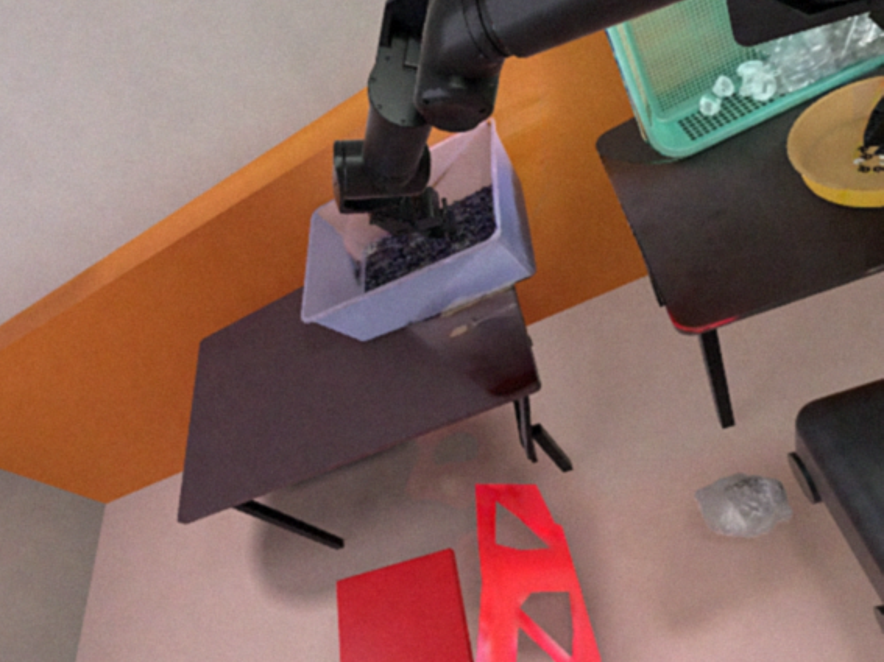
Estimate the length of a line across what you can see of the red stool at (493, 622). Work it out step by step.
Real span: about 51.9 cm
Opposite edges: (338, 628), (588, 619)
Span in the image = sqrt((588 - 338)^2 + (628 - 619)^2) = 250 px
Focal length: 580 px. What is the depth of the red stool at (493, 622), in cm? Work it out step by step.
Depth = focal length * real span / span in the image = 580 * 51.9 / 250 = 120.4 cm
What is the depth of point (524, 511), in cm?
129.4
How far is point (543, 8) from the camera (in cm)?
40.9
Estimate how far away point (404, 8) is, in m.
0.571
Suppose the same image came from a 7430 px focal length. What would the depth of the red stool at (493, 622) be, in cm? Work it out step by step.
Depth = focal length * real span / span in the image = 7430 * 51.9 / 250 = 1542.5 cm
